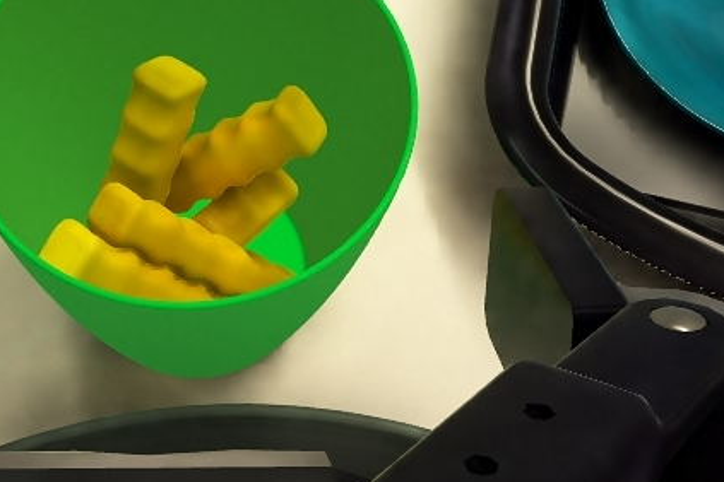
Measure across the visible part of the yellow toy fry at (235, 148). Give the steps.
Real span ~ 1.4 cm
Edges: (221, 119), (251, 179)
Span in the image = sqrt((251 - 221)**2 + (179 - 119)**2) = 67 px
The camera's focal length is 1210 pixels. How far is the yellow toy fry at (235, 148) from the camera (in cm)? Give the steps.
Depth = focal length * real span / span in the image = 1210 * 1.4 / 67 = 25.3 cm
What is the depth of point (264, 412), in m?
0.218
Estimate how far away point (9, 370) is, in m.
0.261
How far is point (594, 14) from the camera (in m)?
0.301
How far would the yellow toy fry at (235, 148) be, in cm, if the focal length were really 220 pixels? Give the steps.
Depth = focal length * real span / span in the image = 220 * 1.4 / 67 = 4.6 cm
